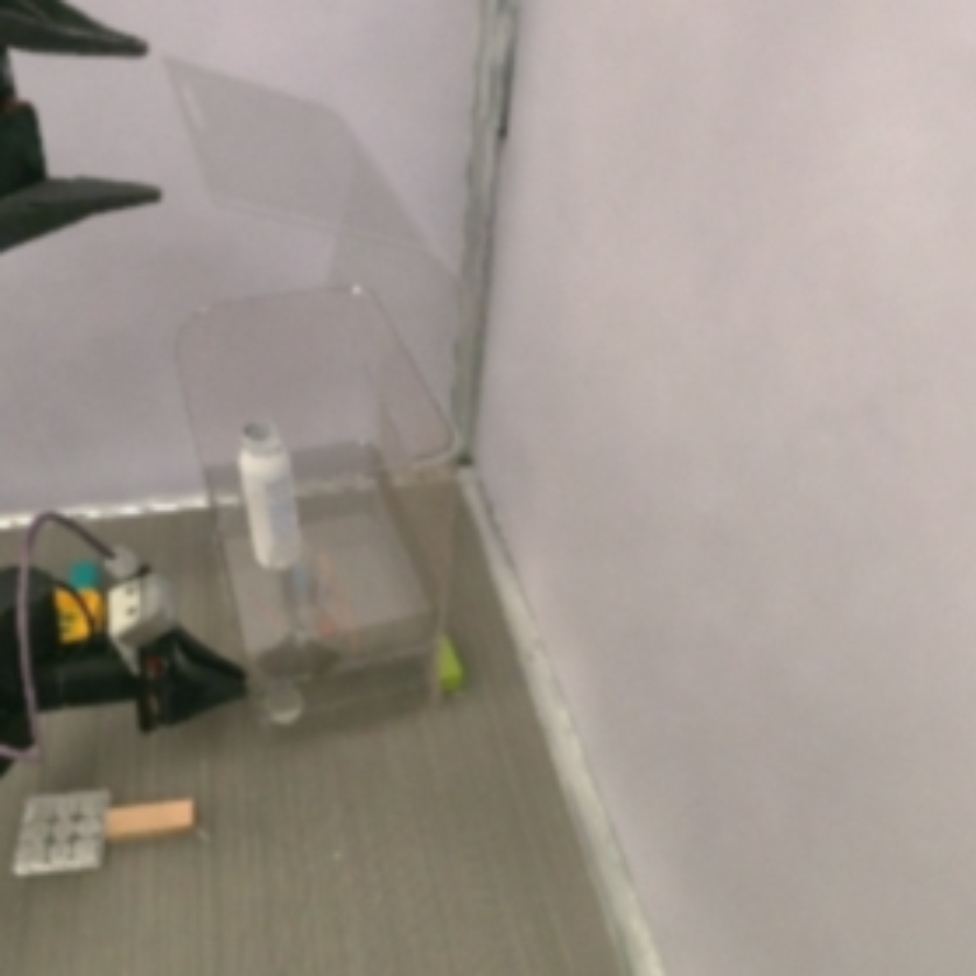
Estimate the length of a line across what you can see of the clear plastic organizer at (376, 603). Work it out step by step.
True size: about 50.9 cm
Edge pixels: (309, 98), (339, 741)
Apparent size = sqrt((339 - 309)^2 + (741 - 98)^2) = 644 px
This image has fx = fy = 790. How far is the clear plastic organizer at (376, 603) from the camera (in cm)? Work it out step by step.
Distance = focal length * true size / apparent size = 790 * 50.9 / 644 = 62.4 cm
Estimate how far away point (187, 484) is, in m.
1.069
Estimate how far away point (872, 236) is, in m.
0.330
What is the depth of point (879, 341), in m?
0.333
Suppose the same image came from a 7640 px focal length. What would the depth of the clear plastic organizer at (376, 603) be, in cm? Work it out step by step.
Distance = focal length * true size / apparent size = 7640 * 50.9 / 644 = 603.8 cm
